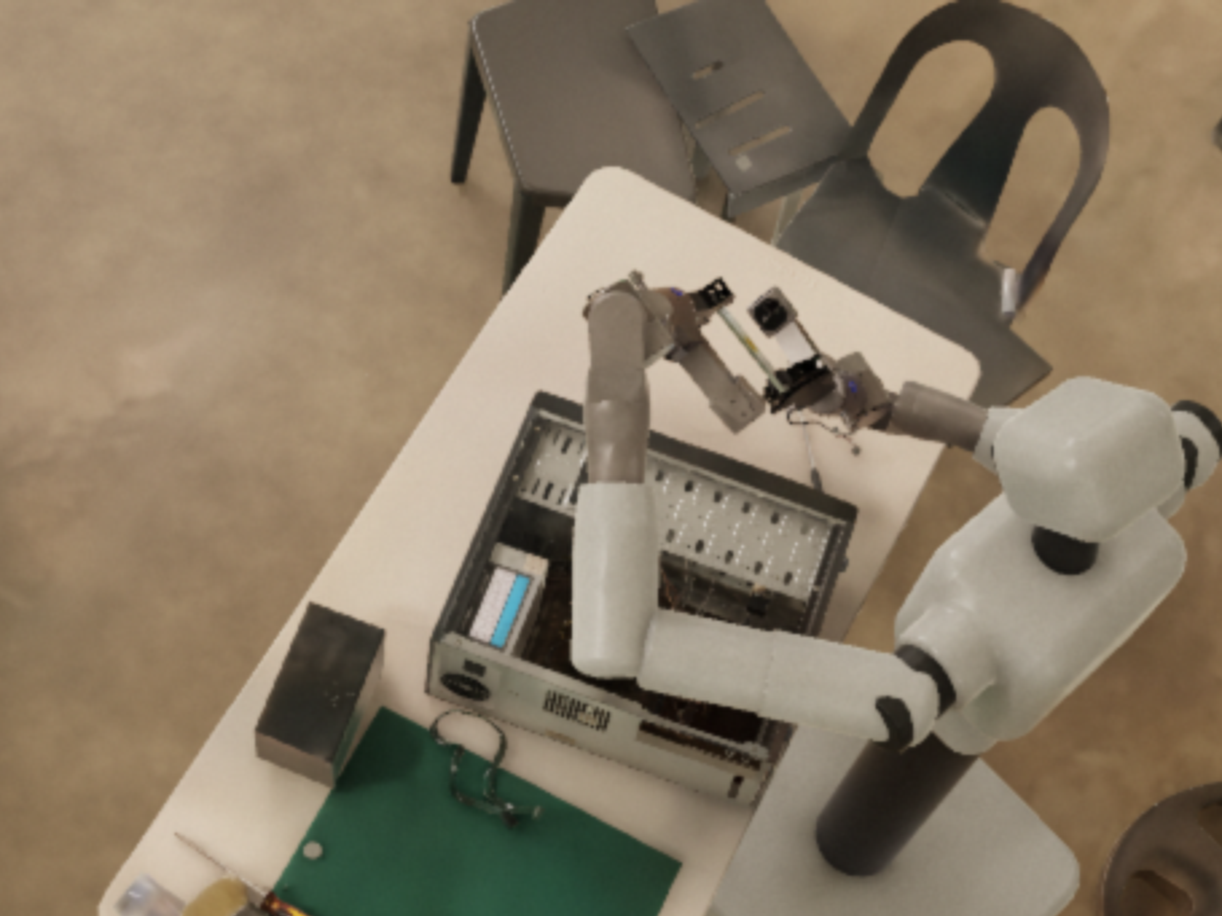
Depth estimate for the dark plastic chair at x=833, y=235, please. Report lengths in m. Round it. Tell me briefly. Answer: Roughly 3.2m from the viewpoint.
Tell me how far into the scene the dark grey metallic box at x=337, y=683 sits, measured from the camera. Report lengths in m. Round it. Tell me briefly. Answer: Roughly 2.3m.
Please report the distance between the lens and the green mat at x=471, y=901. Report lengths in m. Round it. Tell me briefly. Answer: 2.3m.
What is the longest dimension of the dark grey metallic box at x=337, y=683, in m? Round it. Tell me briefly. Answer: Maybe 0.2m.
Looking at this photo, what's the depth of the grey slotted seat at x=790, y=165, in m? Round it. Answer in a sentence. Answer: The depth is 3.2m.
